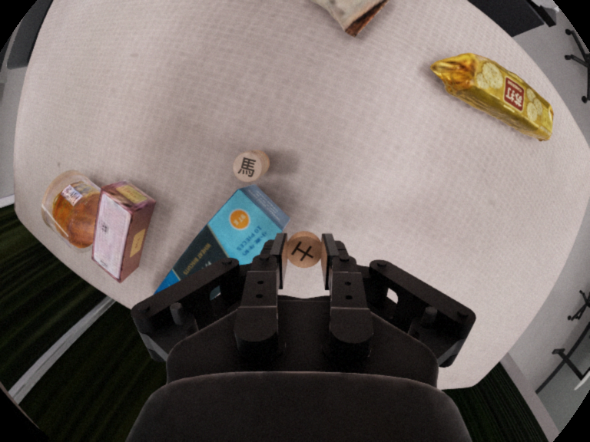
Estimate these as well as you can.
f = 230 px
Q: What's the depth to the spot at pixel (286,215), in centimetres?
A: 22.9 cm.
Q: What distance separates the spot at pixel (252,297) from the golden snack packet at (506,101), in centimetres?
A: 27.7 cm.
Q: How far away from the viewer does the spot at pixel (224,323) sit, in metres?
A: 0.071 m.
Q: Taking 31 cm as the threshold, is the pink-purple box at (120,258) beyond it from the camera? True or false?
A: False.
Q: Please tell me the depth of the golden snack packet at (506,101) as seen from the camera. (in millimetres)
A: 143 mm.
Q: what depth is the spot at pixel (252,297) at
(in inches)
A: 3.0 in.
